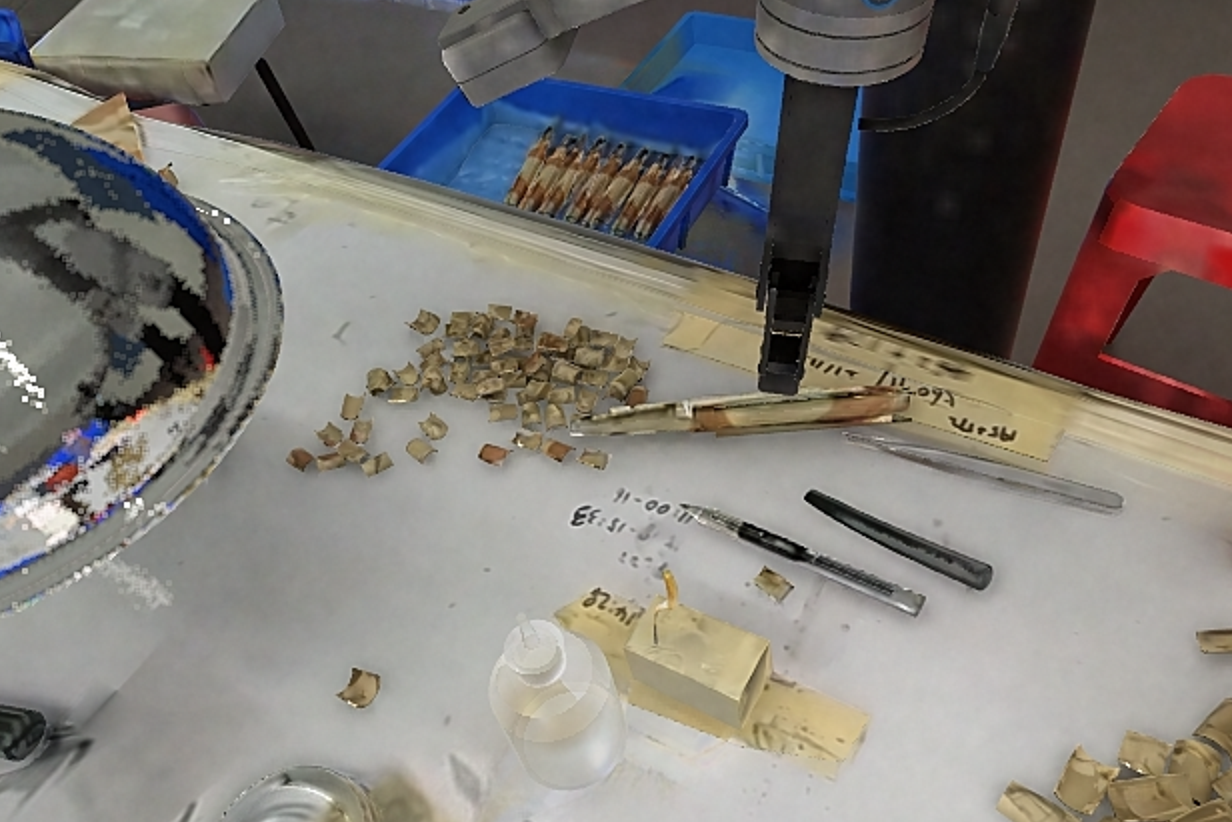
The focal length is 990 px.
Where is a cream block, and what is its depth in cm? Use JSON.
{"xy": [695, 647], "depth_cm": 40.5}
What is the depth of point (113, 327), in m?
0.33
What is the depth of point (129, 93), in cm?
162.8
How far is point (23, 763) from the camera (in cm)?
44.9
